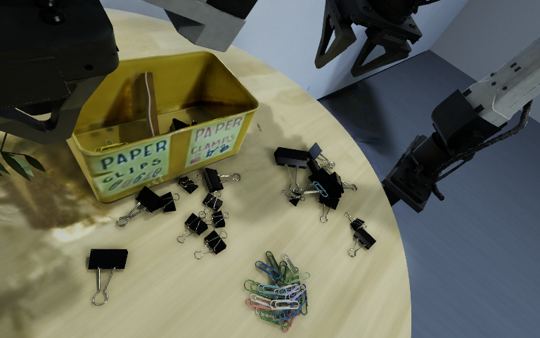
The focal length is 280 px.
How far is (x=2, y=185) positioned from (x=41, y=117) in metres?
0.106

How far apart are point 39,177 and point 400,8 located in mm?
444

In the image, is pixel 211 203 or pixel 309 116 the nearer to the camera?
pixel 211 203

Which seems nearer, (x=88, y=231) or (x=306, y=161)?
(x=88, y=231)

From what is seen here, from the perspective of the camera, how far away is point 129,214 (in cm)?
31.9

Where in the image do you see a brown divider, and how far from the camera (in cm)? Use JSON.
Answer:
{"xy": [152, 101], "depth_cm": 32.6}

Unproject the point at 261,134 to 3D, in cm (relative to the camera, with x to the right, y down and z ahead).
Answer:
(-1.4, -6.0, 48.0)

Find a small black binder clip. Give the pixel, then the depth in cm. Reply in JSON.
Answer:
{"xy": [211, 240], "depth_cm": 32.8}

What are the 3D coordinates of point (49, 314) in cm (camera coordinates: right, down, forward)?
(-19.6, 12.9, 24.7)

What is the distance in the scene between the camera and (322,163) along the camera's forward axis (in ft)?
1.590

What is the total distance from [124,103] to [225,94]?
13.6cm

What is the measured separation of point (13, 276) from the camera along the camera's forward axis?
255 mm

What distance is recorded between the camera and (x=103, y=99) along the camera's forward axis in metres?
0.349

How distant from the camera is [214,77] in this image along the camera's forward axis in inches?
16.39

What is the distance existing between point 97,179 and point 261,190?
0.678 feet

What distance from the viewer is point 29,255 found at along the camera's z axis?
26.8 cm

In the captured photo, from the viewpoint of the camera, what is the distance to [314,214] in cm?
41.2

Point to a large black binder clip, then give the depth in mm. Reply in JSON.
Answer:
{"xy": [298, 158], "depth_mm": 451}

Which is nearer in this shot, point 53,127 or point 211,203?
point 53,127

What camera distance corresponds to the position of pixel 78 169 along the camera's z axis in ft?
1.103
